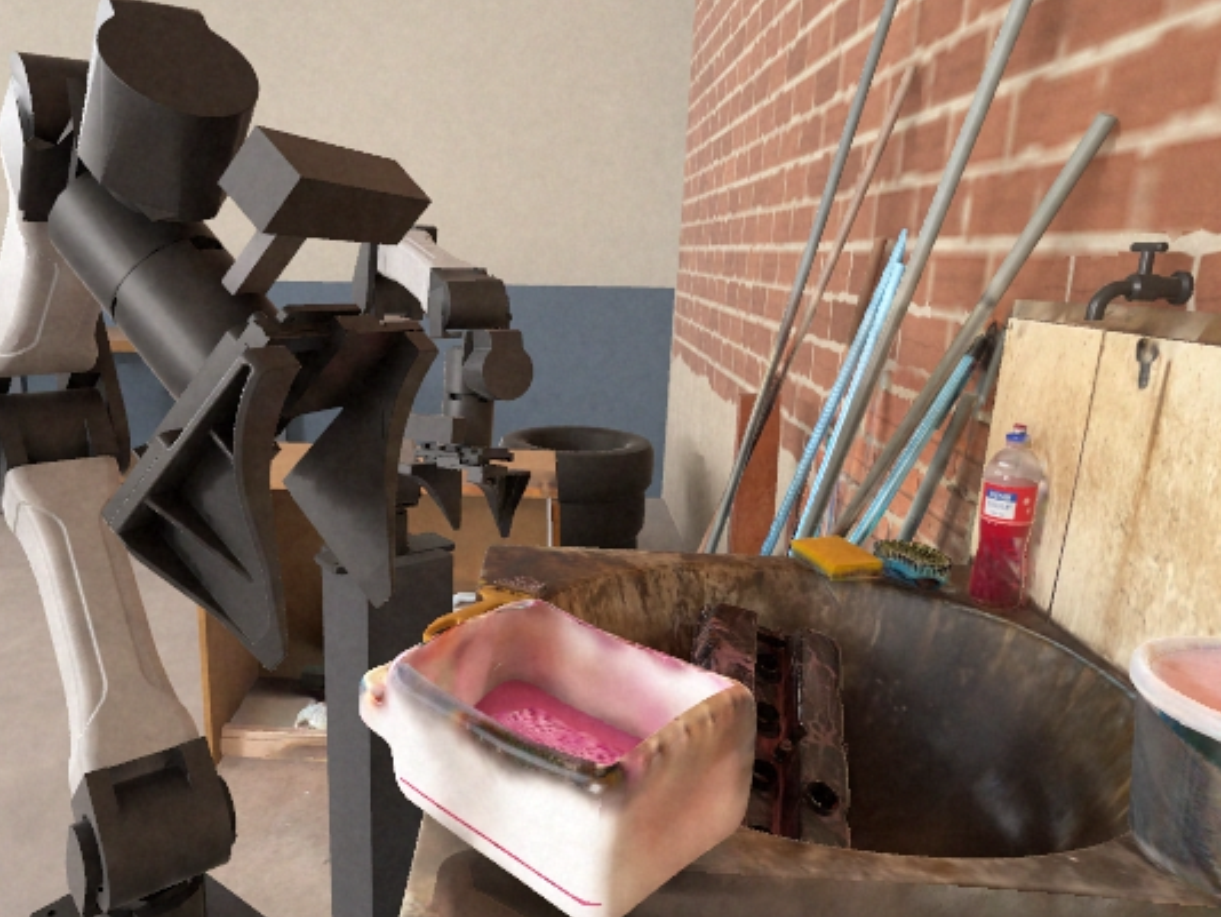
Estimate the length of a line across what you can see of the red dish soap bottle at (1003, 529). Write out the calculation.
Real size ≈ 19.9 cm
Edge pixels: (991, 608), (1016, 448)
Size in the image = √((1016 - 991)² + (608 - 448)²) = 162 px
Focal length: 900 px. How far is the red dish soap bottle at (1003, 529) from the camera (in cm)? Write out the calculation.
Depth = focal length × real size / size in the image = 900 × 19.9 / 162 = 110.6 cm
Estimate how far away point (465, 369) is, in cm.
91.5
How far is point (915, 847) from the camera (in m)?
1.031
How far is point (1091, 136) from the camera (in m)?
1.007
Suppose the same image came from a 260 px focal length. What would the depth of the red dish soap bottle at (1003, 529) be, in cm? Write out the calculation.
Depth = focal length × real size / size in the image = 260 × 19.9 / 162 = 31.9 cm
